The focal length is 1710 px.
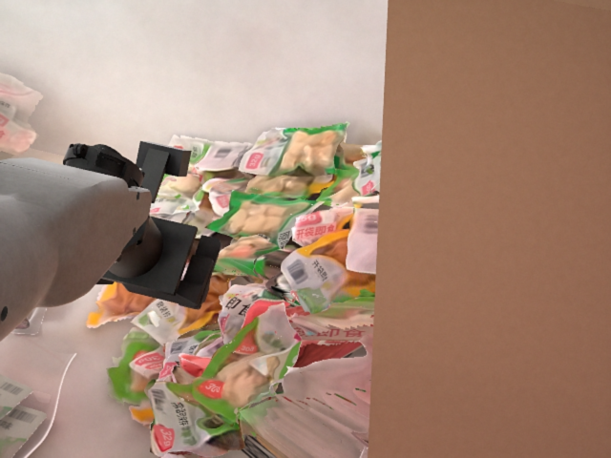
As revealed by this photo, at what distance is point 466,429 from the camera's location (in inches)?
40.94

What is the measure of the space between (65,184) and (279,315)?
15.46 inches

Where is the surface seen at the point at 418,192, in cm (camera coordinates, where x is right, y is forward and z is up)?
(6.3, 95.5, 2.1)

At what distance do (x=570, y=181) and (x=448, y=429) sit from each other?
0.674ft

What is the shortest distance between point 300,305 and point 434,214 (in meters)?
0.72

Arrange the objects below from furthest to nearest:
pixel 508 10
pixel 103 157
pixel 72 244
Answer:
pixel 103 157 > pixel 72 244 > pixel 508 10

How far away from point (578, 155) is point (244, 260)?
2.771 ft

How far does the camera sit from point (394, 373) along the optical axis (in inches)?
40.79

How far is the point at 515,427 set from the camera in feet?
3.36

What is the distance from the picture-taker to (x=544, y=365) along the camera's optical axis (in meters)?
0.99

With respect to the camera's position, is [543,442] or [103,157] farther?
[103,157]

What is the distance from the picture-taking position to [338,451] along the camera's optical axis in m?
1.54

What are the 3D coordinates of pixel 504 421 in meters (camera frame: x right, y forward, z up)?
(0.119, 1.025, -0.115)

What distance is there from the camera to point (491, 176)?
0.93 meters

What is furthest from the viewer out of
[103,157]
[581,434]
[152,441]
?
[152,441]

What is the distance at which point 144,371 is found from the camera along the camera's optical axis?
1.69m

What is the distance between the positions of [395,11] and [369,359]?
0.71 m

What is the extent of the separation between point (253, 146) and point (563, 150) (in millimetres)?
1008

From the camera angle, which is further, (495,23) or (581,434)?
(581,434)

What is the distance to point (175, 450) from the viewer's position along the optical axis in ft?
5.03

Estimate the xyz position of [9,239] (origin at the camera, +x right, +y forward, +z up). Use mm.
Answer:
(-203, 1169, -8)

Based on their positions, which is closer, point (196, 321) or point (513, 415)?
point (513, 415)

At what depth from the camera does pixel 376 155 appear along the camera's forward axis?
178.0 centimetres
